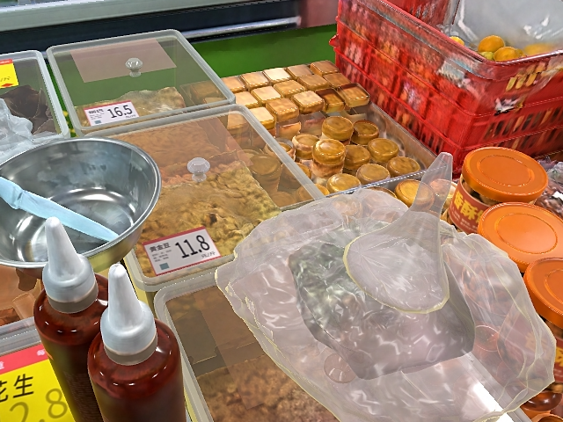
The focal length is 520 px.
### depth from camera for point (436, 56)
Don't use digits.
eighty-four centimetres

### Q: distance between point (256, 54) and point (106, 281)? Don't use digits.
one hundred seventy-three centimetres

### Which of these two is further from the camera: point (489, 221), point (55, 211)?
point (489, 221)

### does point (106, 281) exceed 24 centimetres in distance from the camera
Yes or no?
yes

